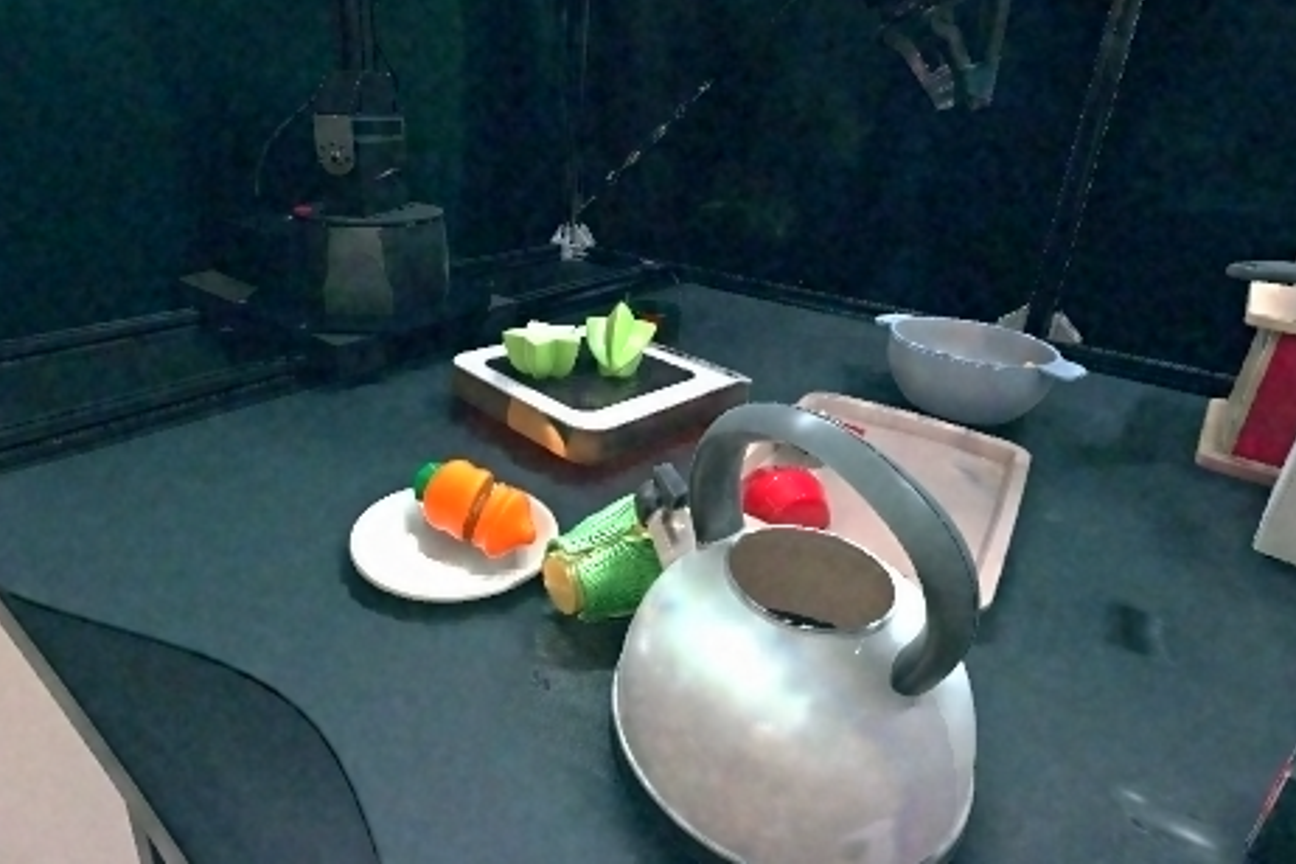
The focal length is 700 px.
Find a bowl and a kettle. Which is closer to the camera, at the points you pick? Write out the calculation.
Bowl: at (983, 388), depth: about 49.8 cm
Kettle: at (854, 750), depth: about 19.0 cm
Compare the depths: 19.0 < 49.8
Closer: kettle
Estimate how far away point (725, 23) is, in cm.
82.2
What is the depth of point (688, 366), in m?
0.51
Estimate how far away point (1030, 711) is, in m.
0.27
